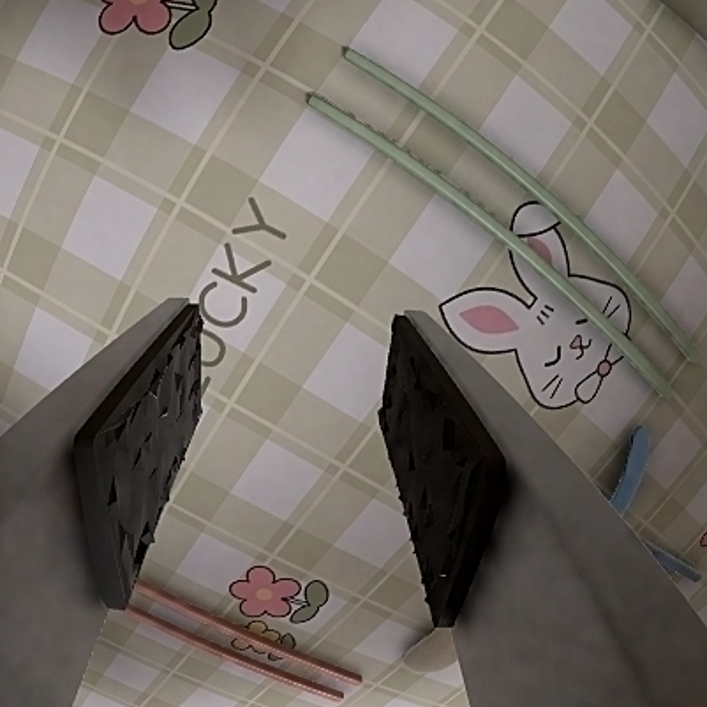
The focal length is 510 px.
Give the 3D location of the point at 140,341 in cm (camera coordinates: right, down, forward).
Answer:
(-2.8, -0.2, 6.3)

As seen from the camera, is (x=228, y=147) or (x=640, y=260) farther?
(x=640, y=260)

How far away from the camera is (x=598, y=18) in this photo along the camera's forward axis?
18.3 cm

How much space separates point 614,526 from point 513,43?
214 mm

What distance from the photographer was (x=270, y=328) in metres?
0.214

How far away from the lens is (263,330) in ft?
0.701

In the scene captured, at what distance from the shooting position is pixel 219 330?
0.212 meters

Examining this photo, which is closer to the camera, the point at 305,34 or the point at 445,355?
the point at 445,355

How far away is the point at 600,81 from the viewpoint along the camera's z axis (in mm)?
192

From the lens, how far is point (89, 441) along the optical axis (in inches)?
1.56

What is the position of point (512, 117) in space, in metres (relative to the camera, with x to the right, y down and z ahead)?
(0.069, -0.100, 0.195)

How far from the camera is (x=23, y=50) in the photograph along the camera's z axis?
0.527 feet

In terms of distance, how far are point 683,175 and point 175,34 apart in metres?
0.235

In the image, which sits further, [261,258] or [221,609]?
[221,609]

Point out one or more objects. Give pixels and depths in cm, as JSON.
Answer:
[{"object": "pink chopstick", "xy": [163, 598], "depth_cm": 24.8}, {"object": "blue spoon", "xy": [639, 434], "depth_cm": 24.2}, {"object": "green chopstick", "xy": [520, 251], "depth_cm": 20.6}]

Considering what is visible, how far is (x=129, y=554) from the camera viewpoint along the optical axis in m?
0.049

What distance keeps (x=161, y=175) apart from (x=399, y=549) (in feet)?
0.703

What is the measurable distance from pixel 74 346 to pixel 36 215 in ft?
0.204
